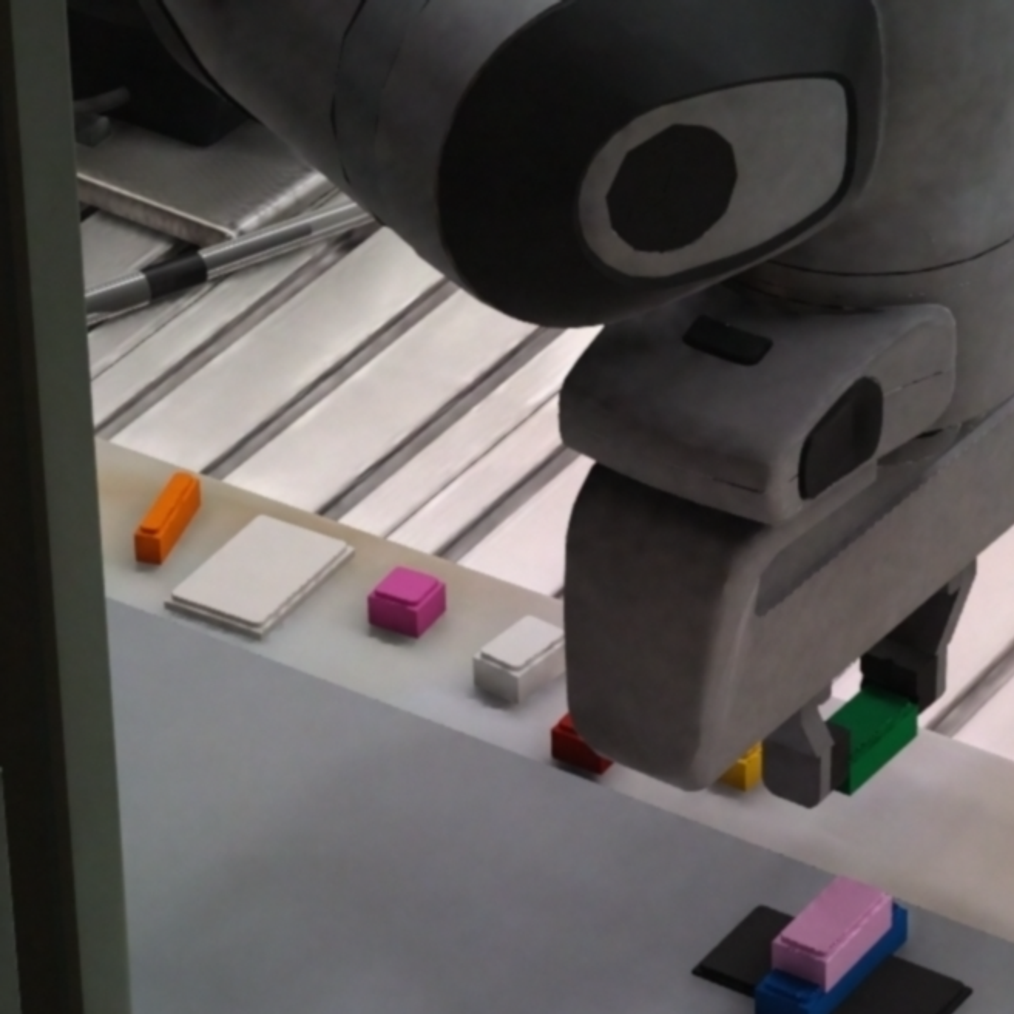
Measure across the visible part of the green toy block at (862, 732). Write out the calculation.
Actual size ≈ 1.9 cm
Opposite edges: (839, 707), (888, 762)
Apparent size = √((888 − 839)² + (762 − 707)²) = 74 px
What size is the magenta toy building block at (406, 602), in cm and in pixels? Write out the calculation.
Actual size ≈ 1.8 cm
Opposite edges: (397, 632), (416, 571)
Apparent size = √((416 − 397)² + (632 − 571)²) = 64 px
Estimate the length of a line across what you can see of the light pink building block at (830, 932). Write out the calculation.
Actual size ≈ 1.8 cm
Opposite edges: (805, 907), (857, 959)
Apparent size = √((857 − 805)² + (959 − 907)²) = 74 px
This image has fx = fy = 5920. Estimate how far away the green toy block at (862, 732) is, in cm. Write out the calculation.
Depth = focal length × actual size ÷ apparent size = 5920 × 1.9 ÷ 74 = 152.0 cm
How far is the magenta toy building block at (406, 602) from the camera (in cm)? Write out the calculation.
Depth = focal length × actual size ÷ apparent size = 5920 × 1.8 ÷ 64 = 166.5 cm
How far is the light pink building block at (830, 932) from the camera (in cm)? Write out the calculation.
Depth = focal length × actual size ÷ apparent size = 5920 × 1.8 ÷ 74 = 144.0 cm
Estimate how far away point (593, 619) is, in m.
1.41
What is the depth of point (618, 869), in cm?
153.5
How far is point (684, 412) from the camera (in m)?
1.38
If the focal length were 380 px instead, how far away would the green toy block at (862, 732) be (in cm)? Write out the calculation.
Depth = focal length × actual size ÷ apparent size = 380 × 1.9 ÷ 74 = 9.8 cm
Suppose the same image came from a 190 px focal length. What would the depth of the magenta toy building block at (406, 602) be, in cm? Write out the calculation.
Depth = focal length × actual size ÷ apparent size = 190 × 1.8 ÷ 64 = 5.3 cm
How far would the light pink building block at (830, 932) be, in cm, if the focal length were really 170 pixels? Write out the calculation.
Depth = focal length × actual size ÷ apparent size = 170 × 1.8 ÷ 74 = 4.1 cm
